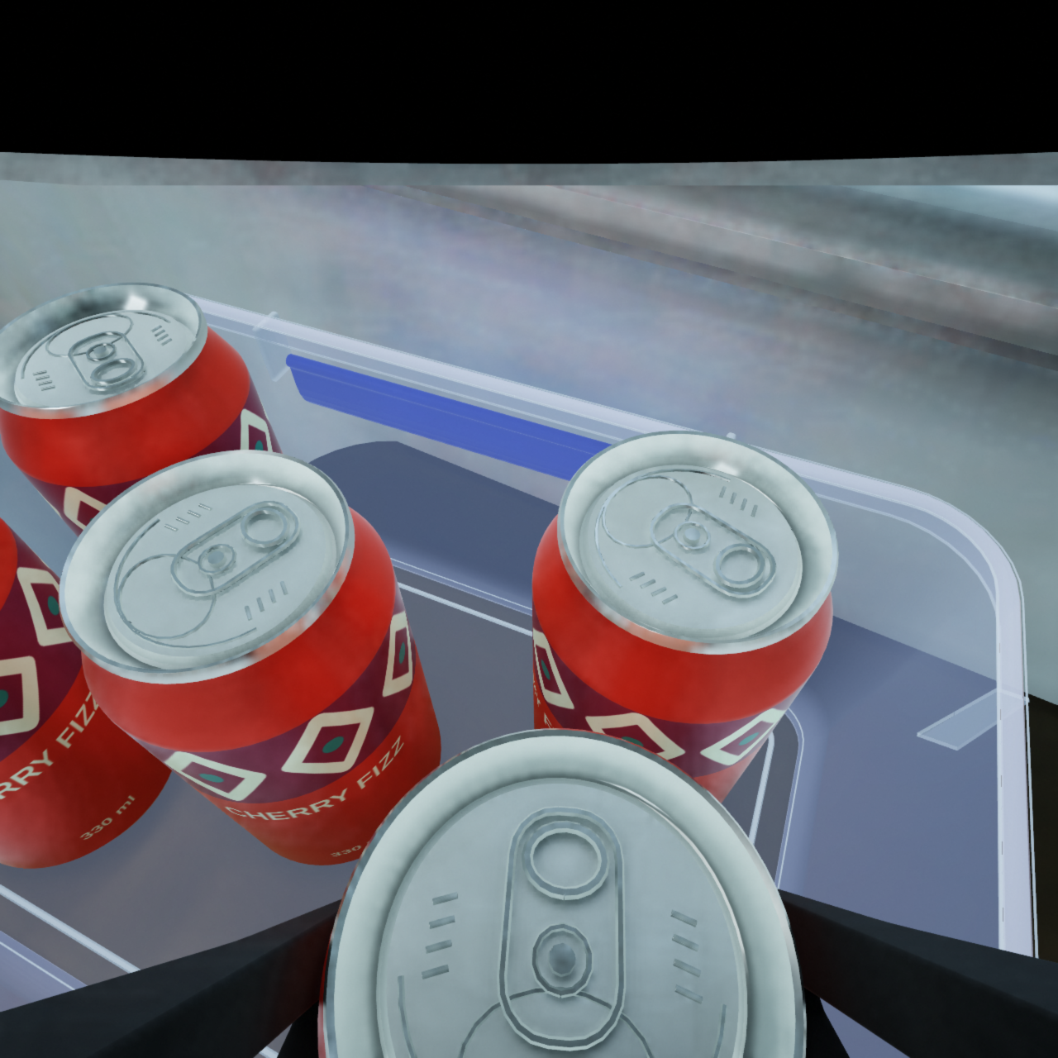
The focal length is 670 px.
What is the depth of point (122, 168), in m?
0.017
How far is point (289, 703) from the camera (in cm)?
12.5
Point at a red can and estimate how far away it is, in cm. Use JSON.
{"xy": [708, 614], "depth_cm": 12.5}
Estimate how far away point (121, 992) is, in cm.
6.2
